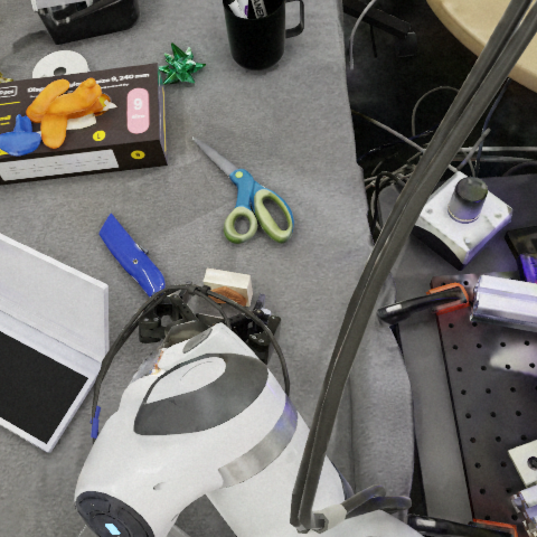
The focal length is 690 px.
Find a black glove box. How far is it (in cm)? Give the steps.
Position in the image: (129, 109)
Endpoints: (65, 75), (77, 176)
Apparent span = √((77 - 65)² + (176 - 75)²) = 102 px
Physical span ≈ 14.1 cm
Depth = focal length × physical span / apparent span = 690 × 14.1 / 102 = 95.4 cm
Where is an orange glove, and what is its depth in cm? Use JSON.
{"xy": [48, 107], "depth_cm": 90.1}
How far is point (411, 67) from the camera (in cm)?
187.4
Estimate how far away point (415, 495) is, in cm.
110.8
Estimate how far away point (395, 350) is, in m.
0.760
